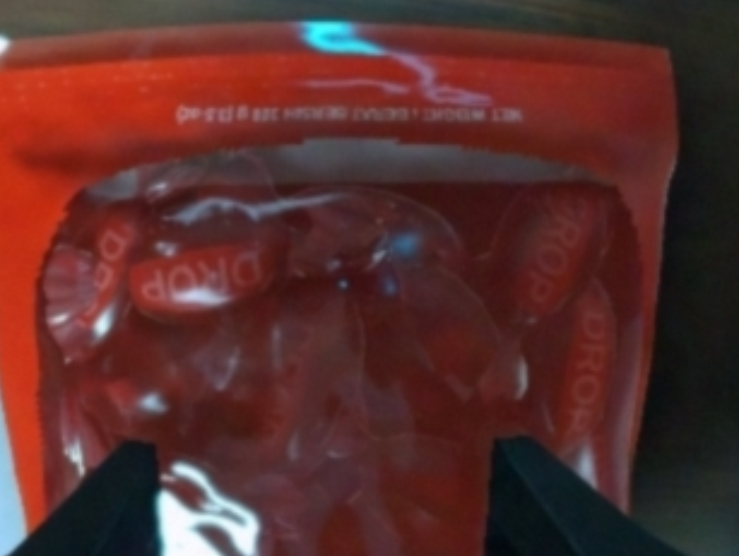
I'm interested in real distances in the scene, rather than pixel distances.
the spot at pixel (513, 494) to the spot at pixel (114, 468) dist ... 5 cm.
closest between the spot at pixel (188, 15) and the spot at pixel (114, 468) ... The spot at pixel (114, 468).
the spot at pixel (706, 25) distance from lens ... 11 cm.
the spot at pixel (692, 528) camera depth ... 12 cm.
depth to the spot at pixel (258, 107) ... 10 cm.
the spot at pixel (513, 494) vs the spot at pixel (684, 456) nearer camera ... The spot at pixel (513, 494).
